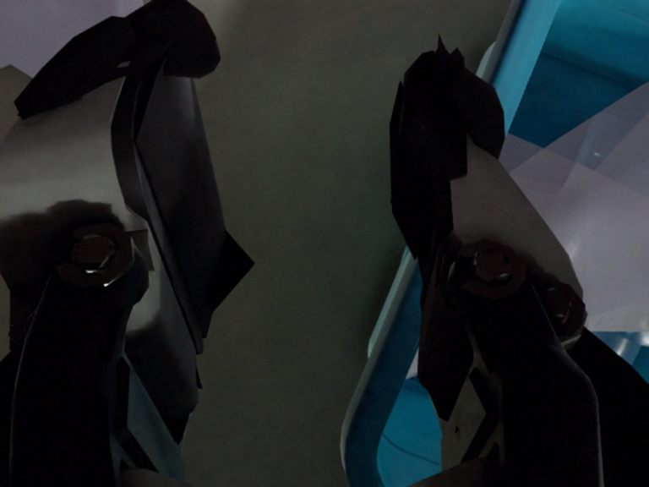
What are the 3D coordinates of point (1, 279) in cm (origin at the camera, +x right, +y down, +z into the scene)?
(-14.2, 1.6, 29.9)

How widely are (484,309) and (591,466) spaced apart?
0.073 feet

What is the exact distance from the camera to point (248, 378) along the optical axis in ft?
1.007

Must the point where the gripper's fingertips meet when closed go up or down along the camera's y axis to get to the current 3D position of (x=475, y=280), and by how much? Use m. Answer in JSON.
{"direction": "down", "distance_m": 0.034}

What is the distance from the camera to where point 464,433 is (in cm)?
8.7

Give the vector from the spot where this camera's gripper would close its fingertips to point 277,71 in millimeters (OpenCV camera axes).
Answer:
(-16, -43, 158)

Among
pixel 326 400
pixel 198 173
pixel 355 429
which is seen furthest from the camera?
pixel 326 400

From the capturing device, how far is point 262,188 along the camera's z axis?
29.3cm

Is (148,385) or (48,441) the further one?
(148,385)

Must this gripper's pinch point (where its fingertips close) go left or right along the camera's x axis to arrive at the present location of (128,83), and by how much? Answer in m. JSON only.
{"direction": "left", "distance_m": 0.021}

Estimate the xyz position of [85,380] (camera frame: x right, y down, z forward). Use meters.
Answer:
(-0.024, 0.014, 0.069)

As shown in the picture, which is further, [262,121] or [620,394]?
[262,121]

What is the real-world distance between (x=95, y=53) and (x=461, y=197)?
0.180 ft

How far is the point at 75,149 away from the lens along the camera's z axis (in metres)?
0.081

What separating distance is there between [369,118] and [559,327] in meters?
0.211

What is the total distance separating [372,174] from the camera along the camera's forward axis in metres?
0.293

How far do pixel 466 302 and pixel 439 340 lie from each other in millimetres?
13

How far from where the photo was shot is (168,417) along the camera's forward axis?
108 mm

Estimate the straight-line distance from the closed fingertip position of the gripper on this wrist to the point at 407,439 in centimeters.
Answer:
16.7

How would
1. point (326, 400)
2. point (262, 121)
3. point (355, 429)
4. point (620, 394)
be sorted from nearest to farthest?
point (620, 394), point (355, 429), point (262, 121), point (326, 400)

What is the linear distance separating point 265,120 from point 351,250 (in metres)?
0.067

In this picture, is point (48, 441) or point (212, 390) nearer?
point (48, 441)

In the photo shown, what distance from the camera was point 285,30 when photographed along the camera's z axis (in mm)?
283

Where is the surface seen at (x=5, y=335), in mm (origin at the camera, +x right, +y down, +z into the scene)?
(-142, 41, 303)

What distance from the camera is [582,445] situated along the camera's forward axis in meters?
0.065

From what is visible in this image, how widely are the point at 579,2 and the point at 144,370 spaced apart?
198mm

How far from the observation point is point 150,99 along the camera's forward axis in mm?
85
